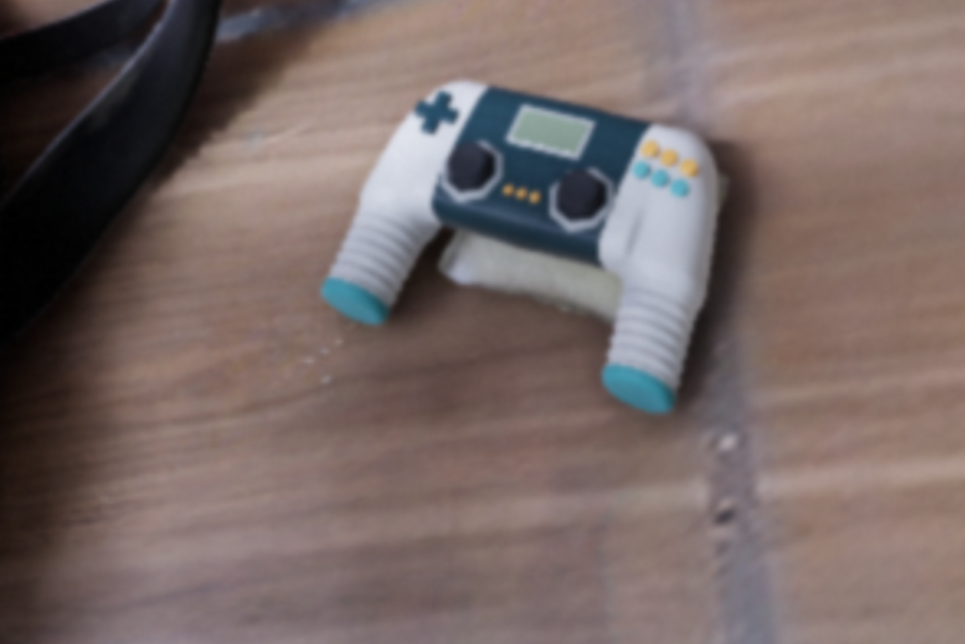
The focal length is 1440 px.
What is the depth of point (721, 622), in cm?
53.0
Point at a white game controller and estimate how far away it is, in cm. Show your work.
Location: (652, 230)
Endpoints: (370, 177), (706, 283)
Size in the image = sqrt((706 - 370)**2 + (283 - 177)**2) = 352 px
Actual size ~ 15.0 cm
Depth = focal length * actual size / size in the image = 1440 * 15.0 / 352 = 61.4 cm
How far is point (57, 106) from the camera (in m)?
0.72
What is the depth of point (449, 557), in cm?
56.8
